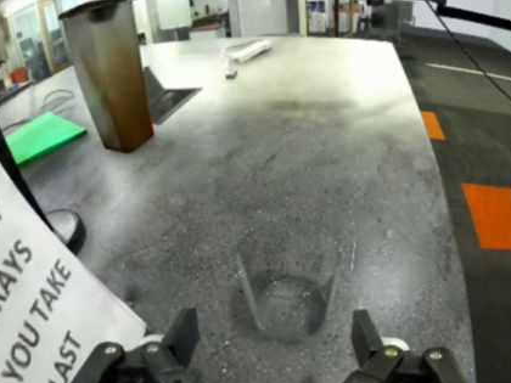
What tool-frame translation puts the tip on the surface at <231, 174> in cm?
Looks like 7.7 cm to the left, 4.8 cm up and 31.3 cm forward.
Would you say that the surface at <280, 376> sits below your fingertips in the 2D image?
Yes.
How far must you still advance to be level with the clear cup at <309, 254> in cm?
Looks like 11.4 cm.
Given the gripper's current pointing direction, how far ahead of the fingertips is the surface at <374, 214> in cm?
22.0 cm.
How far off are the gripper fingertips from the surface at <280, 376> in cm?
11.1 cm from the fingertips.
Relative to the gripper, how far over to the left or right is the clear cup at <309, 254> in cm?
My estimate is 2.9 cm to the right.
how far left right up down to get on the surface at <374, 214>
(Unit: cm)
Translate 12.1 cm to the right and 0.5 cm up.
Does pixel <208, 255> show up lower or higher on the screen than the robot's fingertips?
In the picture, pixel <208, 255> appears higher than the robot's fingertips.
